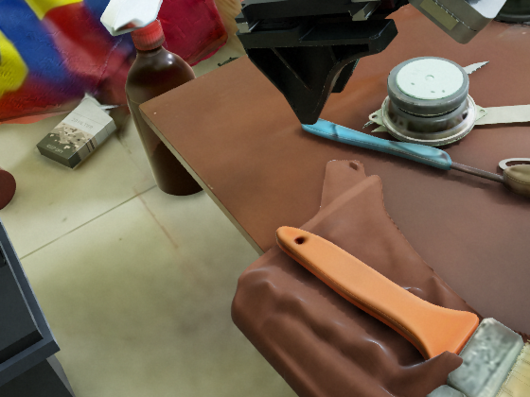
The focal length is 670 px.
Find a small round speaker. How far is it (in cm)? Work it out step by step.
Position in the image: (437, 102)
Opposite edges: (387, 81), (474, 124)
Size in the image = sqrt((474 - 387)**2 + (124 - 81)**2) = 97 px
Actual size ~ 7.5 cm
Distance = focal length * actual size / size in the image = 670 * 7.5 / 97 = 51.8 cm
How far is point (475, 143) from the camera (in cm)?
51.1
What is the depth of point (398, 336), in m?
0.39
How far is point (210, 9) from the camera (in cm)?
101.0
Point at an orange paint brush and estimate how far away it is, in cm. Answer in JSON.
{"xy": [497, 385], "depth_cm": 34.6}
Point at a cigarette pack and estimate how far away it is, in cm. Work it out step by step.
Position in the image: (61, 143)
Opposite edges: (51, 159), (103, 111)
Size in the image = sqrt((103 - 51)**2 + (159 - 111)**2) = 71 px
Actual size ~ 9.2 cm
Distance = focal length * actual size / size in the image = 670 * 9.2 / 71 = 86.8 cm
